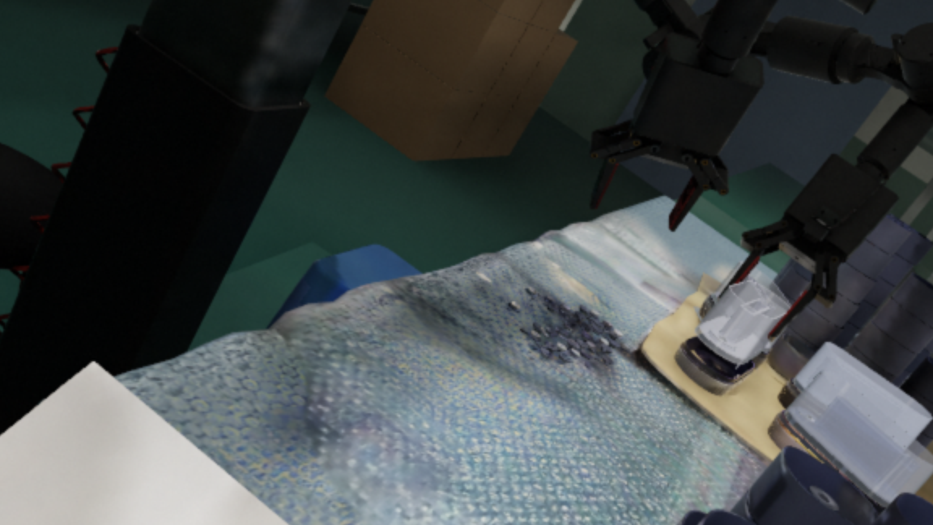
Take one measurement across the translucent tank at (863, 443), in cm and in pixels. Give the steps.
Actual span ~ 16.0 cm
Edge pixels: (803, 390), (917, 490)
Span in pixels = sqrt((917 - 803)**2 + (490 - 390)**2) = 152 px
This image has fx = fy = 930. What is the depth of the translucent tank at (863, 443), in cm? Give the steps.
Depth = focal length * actual span / span in pixels = 930 * 16.0 / 152 = 97.9 cm
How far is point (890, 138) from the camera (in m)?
1.13
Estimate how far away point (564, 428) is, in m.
0.82
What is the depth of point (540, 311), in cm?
103.7
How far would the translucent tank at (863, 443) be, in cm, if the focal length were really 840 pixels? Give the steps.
Depth = focal length * actual span / span in pixels = 840 * 16.0 / 152 = 88.4 cm
